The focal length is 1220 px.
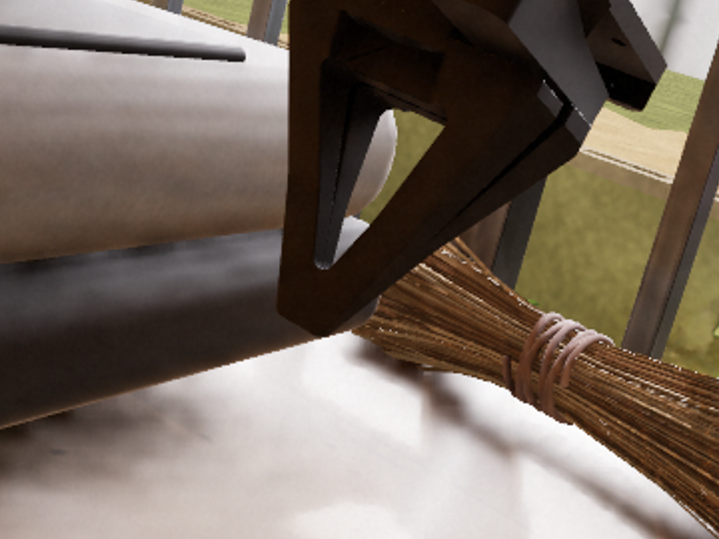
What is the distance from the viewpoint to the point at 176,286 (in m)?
0.550

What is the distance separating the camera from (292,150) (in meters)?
0.291

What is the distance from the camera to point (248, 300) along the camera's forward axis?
1.968ft

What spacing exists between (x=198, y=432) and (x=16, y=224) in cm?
24.1

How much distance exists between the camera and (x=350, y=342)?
88.6 cm

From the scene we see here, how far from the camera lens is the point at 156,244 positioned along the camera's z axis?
56.6 cm

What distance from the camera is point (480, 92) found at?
26.1cm

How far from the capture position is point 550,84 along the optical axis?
269 millimetres

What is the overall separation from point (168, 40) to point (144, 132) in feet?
0.232

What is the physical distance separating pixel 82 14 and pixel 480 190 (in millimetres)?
338

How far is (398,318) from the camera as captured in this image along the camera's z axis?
2.758ft

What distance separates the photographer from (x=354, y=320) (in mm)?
711

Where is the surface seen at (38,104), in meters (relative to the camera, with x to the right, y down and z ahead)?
(-0.120, -0.062, 0.451)

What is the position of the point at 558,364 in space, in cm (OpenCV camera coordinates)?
(12.4, 5.9, 76.8)

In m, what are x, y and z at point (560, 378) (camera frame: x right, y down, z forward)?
(0.125, 0.068, 0.769)

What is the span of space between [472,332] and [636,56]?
1.718 ft
